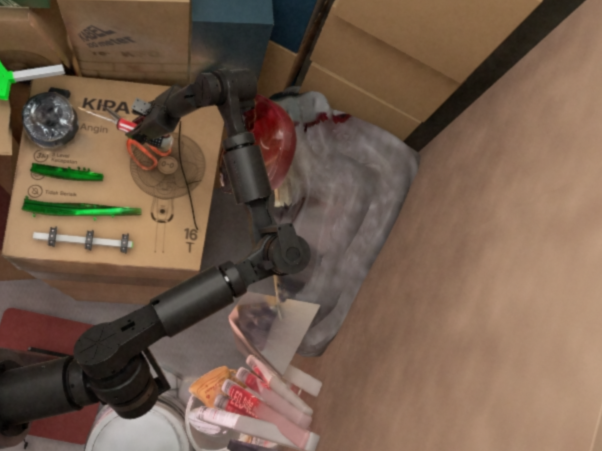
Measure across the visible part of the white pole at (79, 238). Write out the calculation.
Actual size ≈ 24.7 cm
Opposite edges: (33, 234), (132, 244)
Size in the image = √((132 - 33)² + (244 - 234)²) = 100 px
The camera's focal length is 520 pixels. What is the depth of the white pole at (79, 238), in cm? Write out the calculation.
Distance from the camera = focal length · actual size / size in the image = 520 · 24.7 / 100 = 128.4 cm
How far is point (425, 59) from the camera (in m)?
1.29
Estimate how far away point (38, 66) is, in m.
1.41
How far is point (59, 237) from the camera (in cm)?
132.4
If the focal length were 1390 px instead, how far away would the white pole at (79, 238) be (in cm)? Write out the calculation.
Distance from the camera = focal length · actual size / size in the image = 1390 · 24.7 / 100 = 343.3 cm
